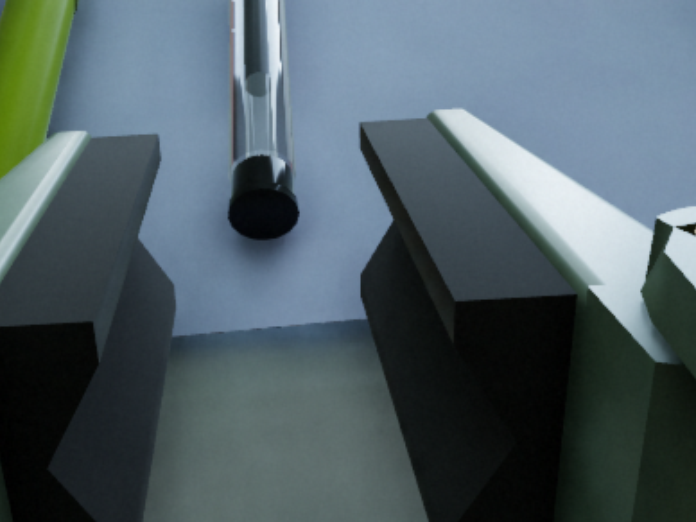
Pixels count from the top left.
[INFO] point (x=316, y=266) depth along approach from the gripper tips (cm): 1.5
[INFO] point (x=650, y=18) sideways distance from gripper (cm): right by 6.8
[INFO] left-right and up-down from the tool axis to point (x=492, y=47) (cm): right by 4.0, up by 1.1
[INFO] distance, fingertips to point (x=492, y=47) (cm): 7.2
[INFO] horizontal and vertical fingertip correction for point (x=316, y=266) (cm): right by 0.8, down by 1.1
